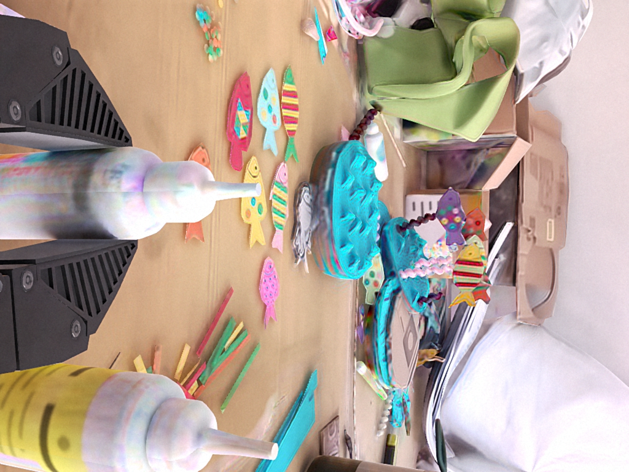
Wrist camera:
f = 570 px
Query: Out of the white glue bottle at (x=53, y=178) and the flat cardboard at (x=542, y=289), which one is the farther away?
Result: the flat cardboard
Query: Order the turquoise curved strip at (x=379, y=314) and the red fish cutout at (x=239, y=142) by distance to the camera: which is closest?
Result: the red fish cutout
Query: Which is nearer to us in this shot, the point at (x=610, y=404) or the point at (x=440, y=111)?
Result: the point at (x=440, y=111)
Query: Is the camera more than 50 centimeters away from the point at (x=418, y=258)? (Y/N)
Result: Y
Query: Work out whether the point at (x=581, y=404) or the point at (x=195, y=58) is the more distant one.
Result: the point at (x=581, y=404)
